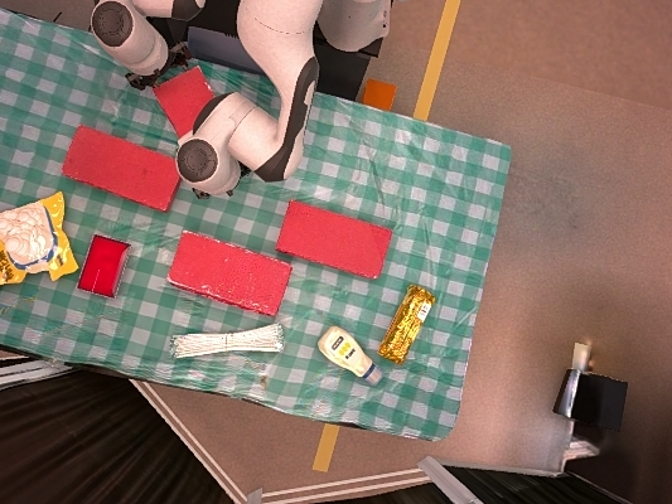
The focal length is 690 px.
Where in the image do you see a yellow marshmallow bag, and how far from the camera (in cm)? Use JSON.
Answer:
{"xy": [5, 237], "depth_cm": 144.2}

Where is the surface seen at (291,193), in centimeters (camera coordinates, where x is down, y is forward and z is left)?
(-13.1, 154.7, 9.9)

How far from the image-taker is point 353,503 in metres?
1.95

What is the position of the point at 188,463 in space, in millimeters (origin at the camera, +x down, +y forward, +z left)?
(560, 1837, 391)

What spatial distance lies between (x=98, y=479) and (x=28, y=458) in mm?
204

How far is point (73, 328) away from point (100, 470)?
1.139 feet

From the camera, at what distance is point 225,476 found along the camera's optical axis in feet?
6.92

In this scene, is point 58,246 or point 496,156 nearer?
point 58,246

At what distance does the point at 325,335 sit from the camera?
1.49 m

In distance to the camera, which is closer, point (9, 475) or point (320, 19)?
point (9, 475)

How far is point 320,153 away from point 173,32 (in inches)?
22.04

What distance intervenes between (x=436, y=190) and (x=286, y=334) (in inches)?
18.55

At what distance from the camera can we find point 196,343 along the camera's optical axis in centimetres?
146.2

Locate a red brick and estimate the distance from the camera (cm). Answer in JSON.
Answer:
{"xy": [307, 231], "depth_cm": 149.7}

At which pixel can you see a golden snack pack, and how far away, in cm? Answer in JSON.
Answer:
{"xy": [411, 325], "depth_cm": 149.8}

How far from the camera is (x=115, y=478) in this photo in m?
1.30

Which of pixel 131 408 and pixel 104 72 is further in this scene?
pixel 131 408

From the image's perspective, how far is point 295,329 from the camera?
1.52m

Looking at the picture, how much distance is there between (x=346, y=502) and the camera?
197.1cm

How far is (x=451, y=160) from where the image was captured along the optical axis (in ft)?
5.22
